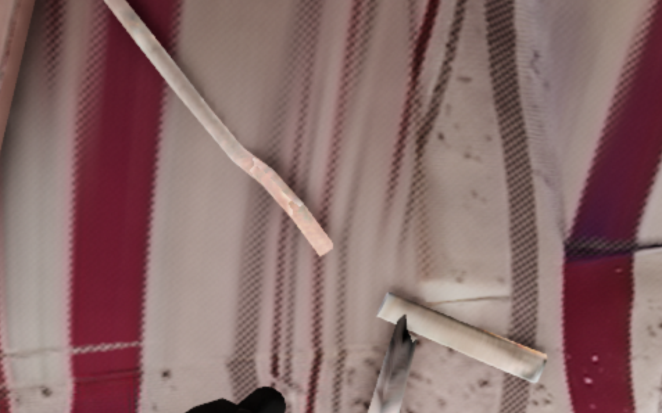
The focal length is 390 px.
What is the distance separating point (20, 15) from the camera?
0.416ft

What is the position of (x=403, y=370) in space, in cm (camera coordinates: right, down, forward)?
(2.7, 6.3, 14.5)

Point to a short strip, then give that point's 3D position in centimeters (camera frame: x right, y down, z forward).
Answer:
(394, 390), at (2.4, 7.0, 14.4)

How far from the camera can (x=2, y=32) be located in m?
0.124

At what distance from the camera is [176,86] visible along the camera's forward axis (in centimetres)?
13.7

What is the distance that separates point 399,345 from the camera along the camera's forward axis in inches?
5.62

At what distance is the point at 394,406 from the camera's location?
0.145 metres

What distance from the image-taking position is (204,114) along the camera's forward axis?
13.9 cm

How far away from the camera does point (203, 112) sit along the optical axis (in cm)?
13.9

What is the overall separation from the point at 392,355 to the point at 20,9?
0.173 m

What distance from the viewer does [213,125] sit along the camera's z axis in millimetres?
139

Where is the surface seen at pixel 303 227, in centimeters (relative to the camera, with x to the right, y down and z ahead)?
(-1.1, 0.9, 14.0)
